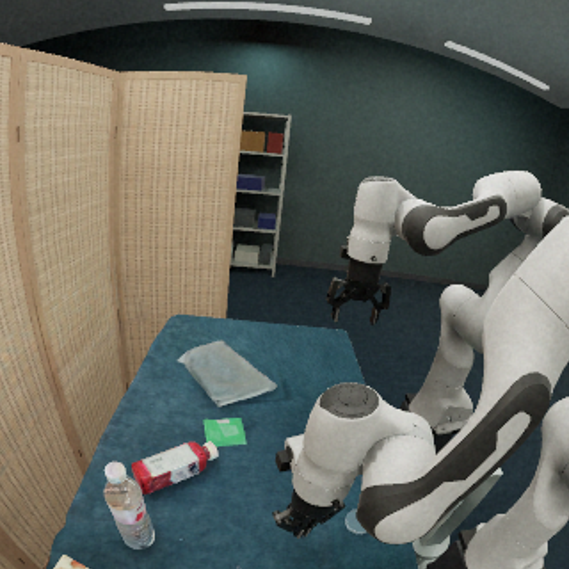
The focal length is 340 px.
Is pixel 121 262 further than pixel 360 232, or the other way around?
pixel 121 262

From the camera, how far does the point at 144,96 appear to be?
3.652 feet

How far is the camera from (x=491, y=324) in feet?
1.034

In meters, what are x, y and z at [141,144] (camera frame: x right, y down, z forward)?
(-0.542, -0.551, 1.182)

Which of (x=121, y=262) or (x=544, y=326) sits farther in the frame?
(x=121, y=262)

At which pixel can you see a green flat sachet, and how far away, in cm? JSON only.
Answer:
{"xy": [219, 427], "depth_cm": 80.5}

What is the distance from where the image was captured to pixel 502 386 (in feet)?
0.875

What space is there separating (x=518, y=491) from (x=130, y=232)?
241.0 centimetres

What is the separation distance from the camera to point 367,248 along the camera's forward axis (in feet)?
2.284

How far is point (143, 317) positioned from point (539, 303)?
4.855ft

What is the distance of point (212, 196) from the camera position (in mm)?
1334

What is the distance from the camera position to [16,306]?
757mm

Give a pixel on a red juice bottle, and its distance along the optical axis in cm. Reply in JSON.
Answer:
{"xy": [187, 461], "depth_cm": 63.3}

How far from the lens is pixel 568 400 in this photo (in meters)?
0.433

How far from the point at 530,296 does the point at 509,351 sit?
5.7cm

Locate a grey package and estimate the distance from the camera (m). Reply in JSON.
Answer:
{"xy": [244, 379], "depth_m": 0.977}

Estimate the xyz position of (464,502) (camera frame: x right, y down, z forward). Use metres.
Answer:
(0.514, 0.581, 0.726)

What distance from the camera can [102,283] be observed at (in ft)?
4.086

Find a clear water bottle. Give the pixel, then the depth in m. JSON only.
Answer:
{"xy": [134, 530], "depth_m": 0.435}

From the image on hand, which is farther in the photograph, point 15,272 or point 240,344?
point 240,344

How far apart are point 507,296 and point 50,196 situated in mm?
1119
